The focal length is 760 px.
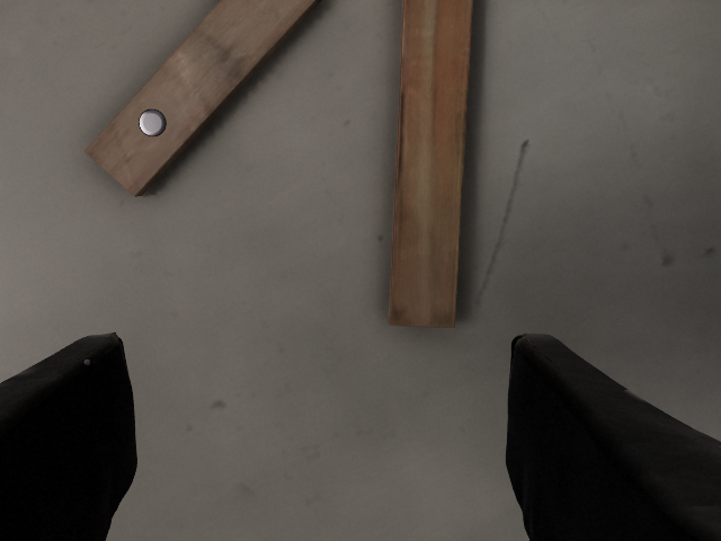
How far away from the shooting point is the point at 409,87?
0.648ft

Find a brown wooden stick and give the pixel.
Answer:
(438, 72)

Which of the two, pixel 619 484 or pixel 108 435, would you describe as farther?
pixel 108 435

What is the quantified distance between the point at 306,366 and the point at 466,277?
0.052 metres

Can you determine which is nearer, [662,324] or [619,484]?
[619,484]

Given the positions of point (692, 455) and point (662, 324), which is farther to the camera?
point (662, 324)

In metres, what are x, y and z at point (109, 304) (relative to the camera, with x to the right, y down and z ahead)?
(-0.070, 0.010, 0.211)

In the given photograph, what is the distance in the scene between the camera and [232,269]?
21.0 cm

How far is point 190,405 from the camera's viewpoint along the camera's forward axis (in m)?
0.215

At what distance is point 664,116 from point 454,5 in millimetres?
66

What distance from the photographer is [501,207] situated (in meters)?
0.210

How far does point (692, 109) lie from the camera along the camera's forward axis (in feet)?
0.680

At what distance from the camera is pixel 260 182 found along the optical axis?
0.207 meters

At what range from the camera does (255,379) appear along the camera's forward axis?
214mm

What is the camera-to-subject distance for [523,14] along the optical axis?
7.99 inches

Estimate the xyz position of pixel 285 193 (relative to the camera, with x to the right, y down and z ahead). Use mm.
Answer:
(-21, -21, 208)

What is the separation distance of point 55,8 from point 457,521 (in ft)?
0.593

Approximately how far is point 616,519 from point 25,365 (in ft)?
0.597
